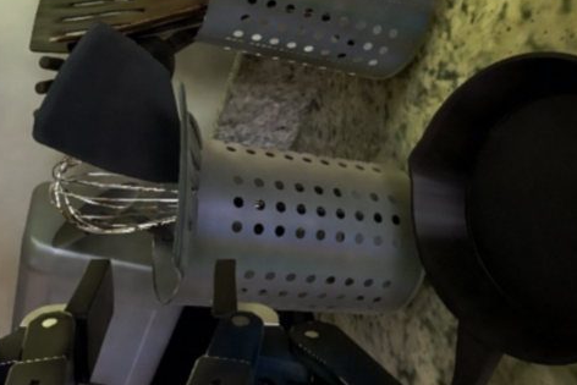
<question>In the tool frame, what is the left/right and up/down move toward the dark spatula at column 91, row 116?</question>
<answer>left 55mm, up 40mm</answer>
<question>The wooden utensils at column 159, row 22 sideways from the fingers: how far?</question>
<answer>left 22mm</answer>
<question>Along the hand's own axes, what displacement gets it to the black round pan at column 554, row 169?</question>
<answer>right 205mm, up 14mm, forward 104mm</answer>
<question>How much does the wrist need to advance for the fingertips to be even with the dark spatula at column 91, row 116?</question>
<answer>124mm</answer>
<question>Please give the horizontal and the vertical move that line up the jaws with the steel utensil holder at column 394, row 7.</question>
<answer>right 154mm, up 107mm</answer>
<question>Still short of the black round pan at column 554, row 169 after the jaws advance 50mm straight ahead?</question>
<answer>yes</answer>
